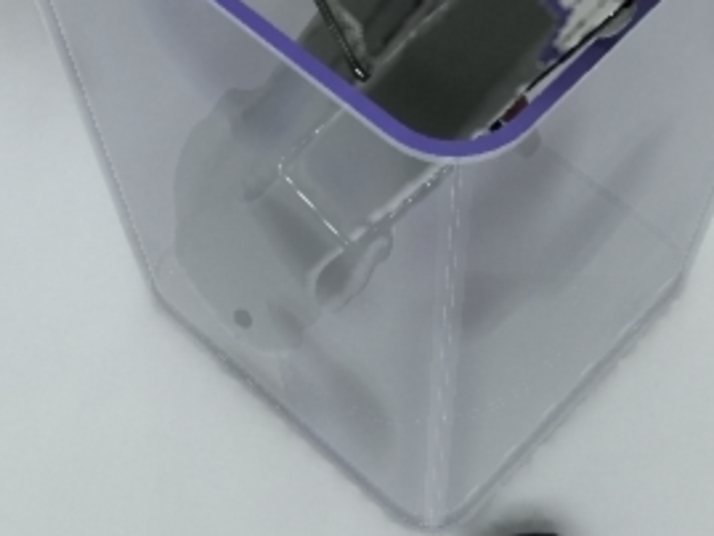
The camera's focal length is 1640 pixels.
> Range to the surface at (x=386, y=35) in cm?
Estimated at 26.3 cm.
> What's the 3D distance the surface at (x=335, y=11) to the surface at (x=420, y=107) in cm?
Close to 4.9 cm.
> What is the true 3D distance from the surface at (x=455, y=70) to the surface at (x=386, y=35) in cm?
Around 4.9 cm.
